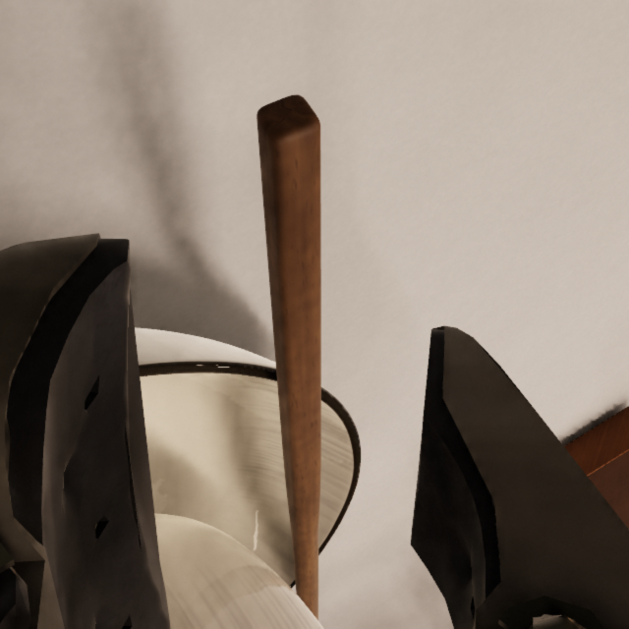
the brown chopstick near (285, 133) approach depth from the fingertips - 18 mm
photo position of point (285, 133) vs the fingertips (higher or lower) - higher
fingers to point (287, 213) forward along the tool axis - 21 mm
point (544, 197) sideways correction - 55 mm right
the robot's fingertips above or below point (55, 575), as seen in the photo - above
